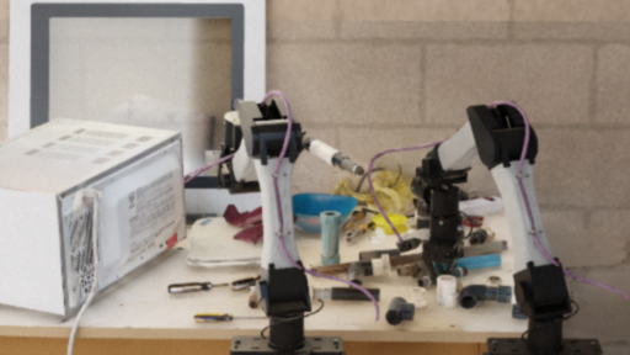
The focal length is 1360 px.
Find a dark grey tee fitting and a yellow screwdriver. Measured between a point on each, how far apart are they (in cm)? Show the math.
Dark grey tee fitting: at (398, 306), depth ~ 262.3 cm
Yellow screwdriver: at (211, 317), depth ~ 262.0 cm
Offset in the image plane ~ 36.1 cm
Depth offset = 262.3 - 262.0 = 0.3 cm
Straight-line distance = sqrt(offset in the image plane**2 + depth offset**2) = sqrt(36.1**2 + 0.3**2) = 36.1 cm
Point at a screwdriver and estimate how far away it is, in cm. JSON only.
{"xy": [186, 287], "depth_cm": 276.4}
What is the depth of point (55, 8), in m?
3.224
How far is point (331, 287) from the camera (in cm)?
272.6
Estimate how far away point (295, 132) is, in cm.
239.3
